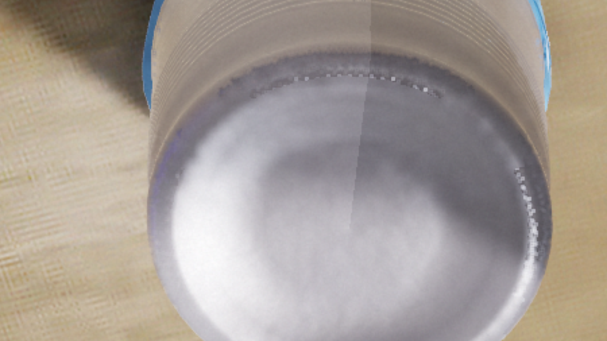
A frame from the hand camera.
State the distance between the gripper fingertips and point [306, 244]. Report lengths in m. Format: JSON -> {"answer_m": 0.015}
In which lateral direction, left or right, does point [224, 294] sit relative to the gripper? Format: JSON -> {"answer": "left"}
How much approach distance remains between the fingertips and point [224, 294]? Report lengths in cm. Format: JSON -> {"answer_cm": 1.4}
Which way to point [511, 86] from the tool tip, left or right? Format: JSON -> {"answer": "right"}
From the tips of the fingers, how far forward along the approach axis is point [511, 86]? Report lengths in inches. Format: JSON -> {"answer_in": 1.1}
